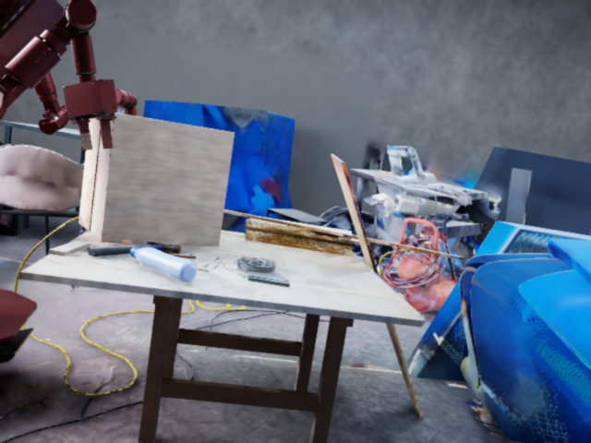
If I drew a straight line from the surface at (53,125) to the small silvery ridged strips near (259,278), how long would it be? Answer in a sentence. I get 111 centimetres.
Does the plywood board near (369,255) fall at a range of less than 260 centimetres from the camera? (Y/N) Y
I'd like the distance from the camera to the small silvery ridged strips near (259,278). Tell me briefly. Around 151 centimetres.
